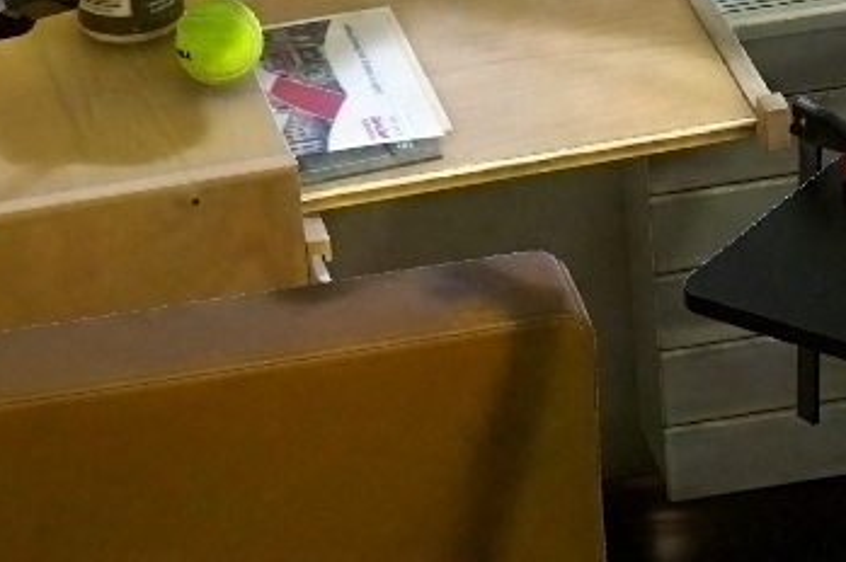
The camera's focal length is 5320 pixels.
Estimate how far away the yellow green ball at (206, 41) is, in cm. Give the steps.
True size ≈ 6.6 cm
Edges: (175, 41), (261, 41)
Size in pixels = 261 - 175 = 86 px
Depth = focal length * true size / size in pixels = 5320 * 6.6 / 86 = 408.3 cm
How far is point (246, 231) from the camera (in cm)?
394.2
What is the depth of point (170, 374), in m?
3.76
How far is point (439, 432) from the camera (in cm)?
380.3
